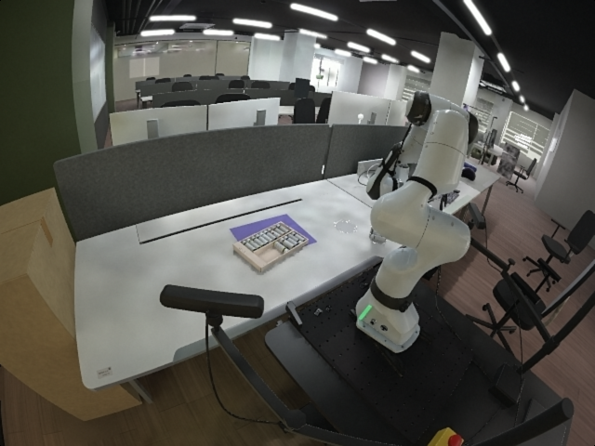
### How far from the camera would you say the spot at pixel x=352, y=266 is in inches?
~42.2 inches

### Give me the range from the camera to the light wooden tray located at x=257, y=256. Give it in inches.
~39.5 inches

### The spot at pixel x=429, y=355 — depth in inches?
~25.8 inches

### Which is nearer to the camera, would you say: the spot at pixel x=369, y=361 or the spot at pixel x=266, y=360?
the spot at pixel x=369, y=361

